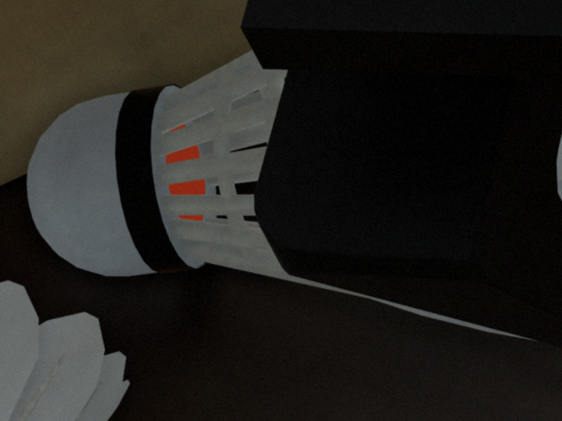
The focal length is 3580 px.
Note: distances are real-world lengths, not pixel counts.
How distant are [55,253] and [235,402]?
3.4 centimetres

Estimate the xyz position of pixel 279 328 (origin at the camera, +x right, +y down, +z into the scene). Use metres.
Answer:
(0.000, 0.016, 0.470)

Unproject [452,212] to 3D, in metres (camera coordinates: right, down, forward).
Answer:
(0.014, 0.000, 0.294)

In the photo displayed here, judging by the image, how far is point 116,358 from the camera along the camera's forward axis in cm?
43.7

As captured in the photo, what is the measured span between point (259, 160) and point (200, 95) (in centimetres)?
1.5

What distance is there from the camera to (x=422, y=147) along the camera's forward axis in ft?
0.978

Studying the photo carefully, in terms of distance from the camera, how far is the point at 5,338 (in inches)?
16.62

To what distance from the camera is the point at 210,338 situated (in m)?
0.470

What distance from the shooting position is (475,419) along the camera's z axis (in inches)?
18.11

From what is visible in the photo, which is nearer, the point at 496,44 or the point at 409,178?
the point at 496,44

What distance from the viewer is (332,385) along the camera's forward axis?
46.5 cm

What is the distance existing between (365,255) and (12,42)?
0.574 feet

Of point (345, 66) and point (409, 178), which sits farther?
point (409, 178)

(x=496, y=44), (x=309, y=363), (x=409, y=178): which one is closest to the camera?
(x=496, y=44)

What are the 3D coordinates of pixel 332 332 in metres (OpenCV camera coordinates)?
(0.007, 0.016, 0.469)

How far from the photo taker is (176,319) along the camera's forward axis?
0.472m

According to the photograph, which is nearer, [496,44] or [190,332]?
[496,44]

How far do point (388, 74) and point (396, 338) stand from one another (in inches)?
6.57

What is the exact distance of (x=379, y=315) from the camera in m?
0.470

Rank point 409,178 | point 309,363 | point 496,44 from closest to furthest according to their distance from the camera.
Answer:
point 496,44
point 409,178
point 309,363

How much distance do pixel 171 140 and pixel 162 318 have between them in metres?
0.029

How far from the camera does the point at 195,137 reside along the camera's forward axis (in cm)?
45.4
